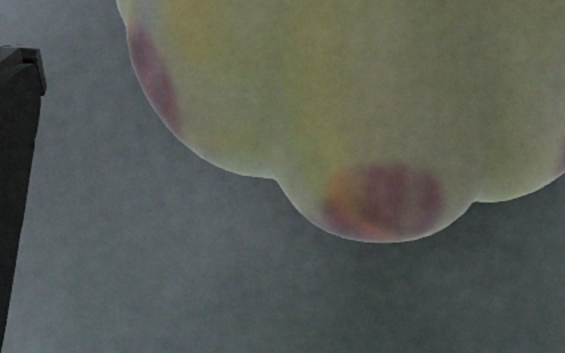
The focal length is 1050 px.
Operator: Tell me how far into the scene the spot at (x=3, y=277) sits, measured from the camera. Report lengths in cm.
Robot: 9.9 cm
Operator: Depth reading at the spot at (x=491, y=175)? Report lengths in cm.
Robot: 10.9 cm
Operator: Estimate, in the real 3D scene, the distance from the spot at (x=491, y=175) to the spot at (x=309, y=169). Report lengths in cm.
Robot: 2.0 cm
